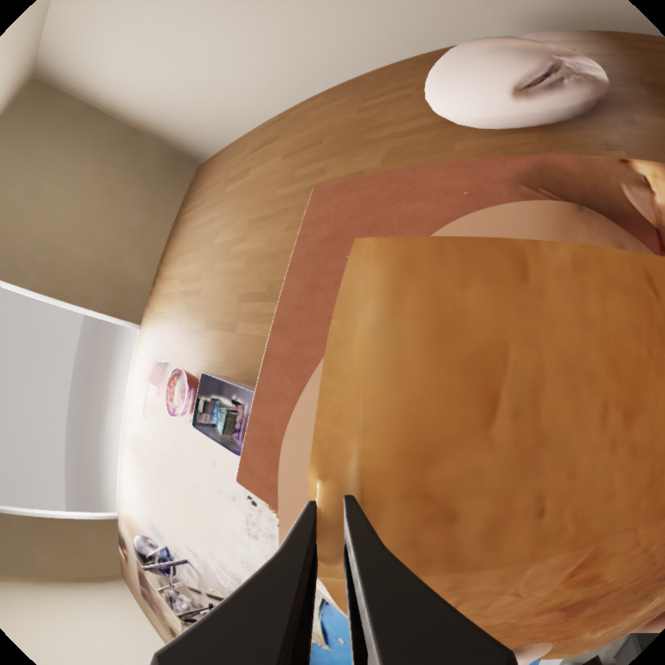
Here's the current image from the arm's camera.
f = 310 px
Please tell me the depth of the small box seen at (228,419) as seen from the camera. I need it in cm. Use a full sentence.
Looking through the camera, the small box seen at (228,419) is about 165.8 centimetres away.
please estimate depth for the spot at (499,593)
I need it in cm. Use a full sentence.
The spot at (499,593) is at a depth of 10.5 centimetres.
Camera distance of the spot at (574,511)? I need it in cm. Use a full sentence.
From where the picture was taken, the spot at (574,511) is about 8.8 centimetres away.
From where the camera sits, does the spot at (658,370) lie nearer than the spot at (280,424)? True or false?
true
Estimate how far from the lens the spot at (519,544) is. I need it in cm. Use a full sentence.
The spot at (519,544) appears at a camera distance of 9.1 centimetres.
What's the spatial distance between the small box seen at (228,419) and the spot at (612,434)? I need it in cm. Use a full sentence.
Going straight from the small box seen at (228,419) to the spot at (612,434) covers 178.9 centimetres.
